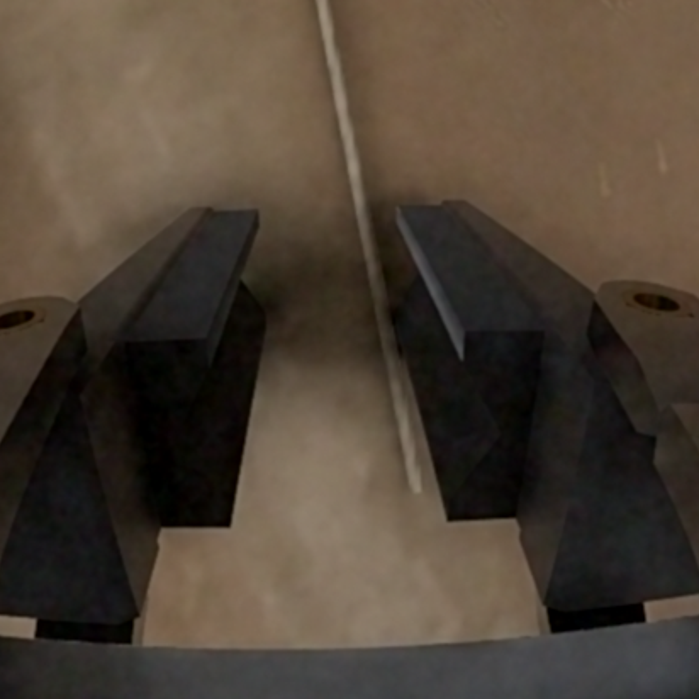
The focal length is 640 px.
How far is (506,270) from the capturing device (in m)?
0.07

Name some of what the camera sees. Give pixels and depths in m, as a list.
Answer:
- thin off-white stick (372, 275): 0.112 m

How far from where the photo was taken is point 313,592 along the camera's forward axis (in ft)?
0.37

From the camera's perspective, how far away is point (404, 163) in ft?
0.38

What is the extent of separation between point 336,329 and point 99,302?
0.190 feet

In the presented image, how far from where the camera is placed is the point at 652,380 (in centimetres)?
3.6

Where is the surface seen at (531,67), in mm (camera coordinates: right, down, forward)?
(37, -57, 118)

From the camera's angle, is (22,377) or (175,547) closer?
(22,377)

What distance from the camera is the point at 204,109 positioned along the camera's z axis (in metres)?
0.12

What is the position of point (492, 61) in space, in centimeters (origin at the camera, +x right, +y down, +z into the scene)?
(2.9, -5.7, 11.7)

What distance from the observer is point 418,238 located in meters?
0.09

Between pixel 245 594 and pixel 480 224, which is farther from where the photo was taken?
pixel 245 594

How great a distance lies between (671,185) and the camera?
0.390 ft

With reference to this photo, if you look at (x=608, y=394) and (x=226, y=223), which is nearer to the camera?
(x=608, y=394)

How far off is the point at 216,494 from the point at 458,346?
0.091 ft

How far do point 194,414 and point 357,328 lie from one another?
0.173ft

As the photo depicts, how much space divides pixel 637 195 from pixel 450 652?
0.384 feet

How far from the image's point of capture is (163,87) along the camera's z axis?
0.376ft
